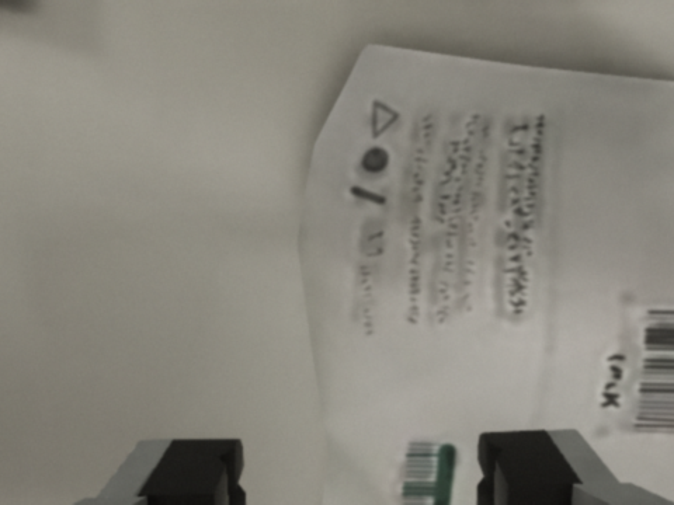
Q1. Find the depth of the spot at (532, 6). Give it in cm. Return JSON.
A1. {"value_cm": 14.0}

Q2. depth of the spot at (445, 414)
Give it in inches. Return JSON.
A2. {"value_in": 6.2}

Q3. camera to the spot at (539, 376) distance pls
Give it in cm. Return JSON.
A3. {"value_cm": 15.0}

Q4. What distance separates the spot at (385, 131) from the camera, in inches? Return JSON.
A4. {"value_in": 5.6}

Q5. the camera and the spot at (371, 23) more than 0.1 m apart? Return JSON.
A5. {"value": true}

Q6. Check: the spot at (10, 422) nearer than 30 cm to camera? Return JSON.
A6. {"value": true}

